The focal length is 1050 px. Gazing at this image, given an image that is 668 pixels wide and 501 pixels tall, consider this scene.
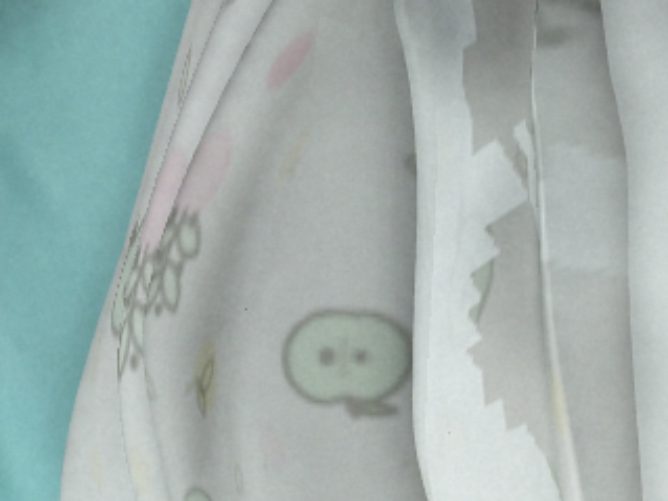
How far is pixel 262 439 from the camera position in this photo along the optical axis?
0.600ft

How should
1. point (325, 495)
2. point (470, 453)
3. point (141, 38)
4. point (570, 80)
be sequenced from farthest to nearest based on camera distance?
point (141, 38), point (325, 495), point (470, 453), point (570, 80)

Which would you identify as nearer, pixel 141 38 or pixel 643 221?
pixel 643 221

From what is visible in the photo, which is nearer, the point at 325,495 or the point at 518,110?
the point at 518,110

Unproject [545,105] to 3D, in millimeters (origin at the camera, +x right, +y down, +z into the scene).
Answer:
(28, -19, 136)

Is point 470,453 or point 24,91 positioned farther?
point 24,91

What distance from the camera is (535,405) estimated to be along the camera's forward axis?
154 millimetres

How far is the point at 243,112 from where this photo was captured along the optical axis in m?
0.173

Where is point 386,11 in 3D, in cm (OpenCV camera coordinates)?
(0.9, -3.9, 17.4)

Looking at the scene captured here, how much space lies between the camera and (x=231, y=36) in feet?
0.576

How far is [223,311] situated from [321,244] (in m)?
0.022

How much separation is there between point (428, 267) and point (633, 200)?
32 millimetres

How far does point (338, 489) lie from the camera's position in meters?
0.183

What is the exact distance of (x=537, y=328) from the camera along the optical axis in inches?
5.82

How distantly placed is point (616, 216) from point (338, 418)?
0.064m

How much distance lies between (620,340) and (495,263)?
0.070 ft

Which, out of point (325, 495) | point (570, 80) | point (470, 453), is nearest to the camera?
point (570, 80)

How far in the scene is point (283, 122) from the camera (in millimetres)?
177

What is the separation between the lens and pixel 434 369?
0.157 meters

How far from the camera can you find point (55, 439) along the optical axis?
9.57 inches

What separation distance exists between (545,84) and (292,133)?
0.179 ft

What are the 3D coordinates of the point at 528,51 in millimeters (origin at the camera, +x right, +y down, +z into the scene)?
(27, -27, 144)

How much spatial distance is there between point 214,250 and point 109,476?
59 mm
